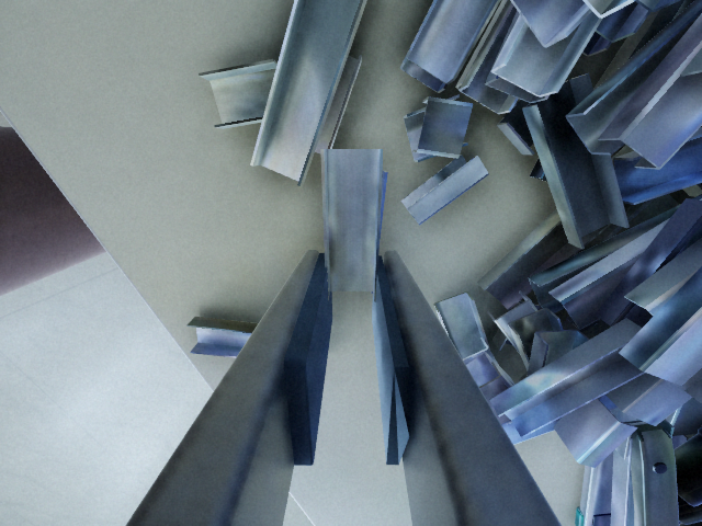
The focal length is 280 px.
(1) What's the depth of the long metal channel at (x=330, y=39) in this frame?
Solution: approx. 6.3 cm
(2) How far back from the lens is the metal strip at (x=342, y=173)?
Solution: approx. 6.4 cm
(3) What depth would a depth sensor at the camera report for the surface at (x=0, y=190)?
Solution: approx. 26.1 cm
